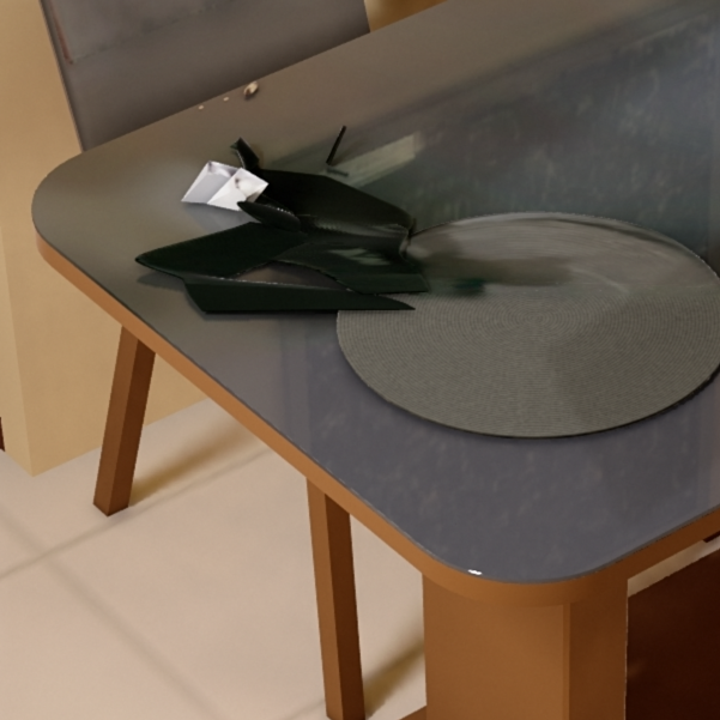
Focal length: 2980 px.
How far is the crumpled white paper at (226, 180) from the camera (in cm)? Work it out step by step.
Actual size ≈ 4.2 cm
Edges: (222, 206), (229, 166)
Size in pixels = √((229 − 222)² + (206 − 166)²) = 41 px
Distance = focal length × actual size / size in pixels = 2980 × 4.2 / 41 = 305.3 cm
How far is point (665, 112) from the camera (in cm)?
319.6
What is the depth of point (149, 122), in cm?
352.9
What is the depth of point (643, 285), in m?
2.93
